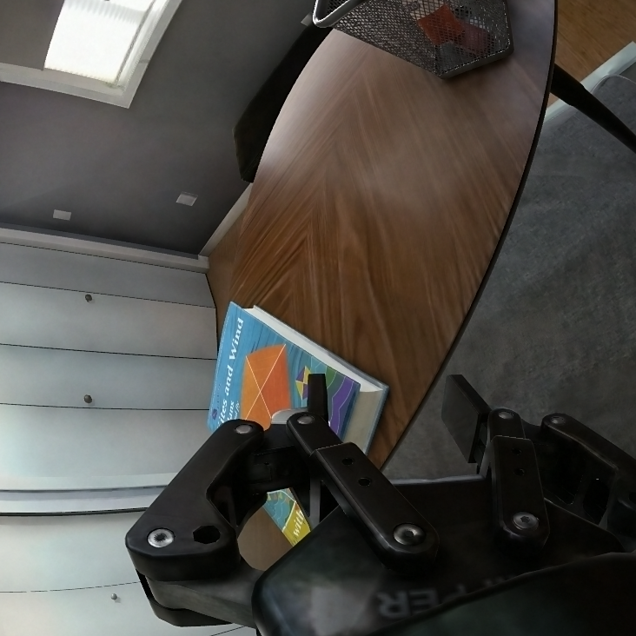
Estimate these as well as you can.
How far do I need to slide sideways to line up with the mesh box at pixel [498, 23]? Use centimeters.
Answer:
Roughly 8.8 cm to the right for the mesh box at pixel [498, 23].
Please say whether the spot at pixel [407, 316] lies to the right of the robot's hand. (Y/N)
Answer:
Y
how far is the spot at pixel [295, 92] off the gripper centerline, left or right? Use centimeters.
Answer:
About 5.3 cm to the left, I think.
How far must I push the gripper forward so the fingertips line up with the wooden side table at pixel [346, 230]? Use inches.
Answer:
Around 7.5 in to go.
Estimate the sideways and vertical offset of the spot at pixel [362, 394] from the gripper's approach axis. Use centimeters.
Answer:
The sideways and vertical offset from the gripper's axis to the spot at pixel [362, 394] is 0.2 cm to the right and 4.2 cm down.
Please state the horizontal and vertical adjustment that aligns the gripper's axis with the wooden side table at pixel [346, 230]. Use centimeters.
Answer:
Aligning the claw with the wooden side table at pixel [346, 230] in the end effector's frame takes 0.2 cm to the left and 6.2 cm up.
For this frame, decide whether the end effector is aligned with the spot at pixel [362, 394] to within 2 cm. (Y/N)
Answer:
N
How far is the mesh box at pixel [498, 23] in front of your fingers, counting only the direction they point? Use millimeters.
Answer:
It's 76 mm.
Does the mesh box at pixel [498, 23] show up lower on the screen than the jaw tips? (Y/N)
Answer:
N.
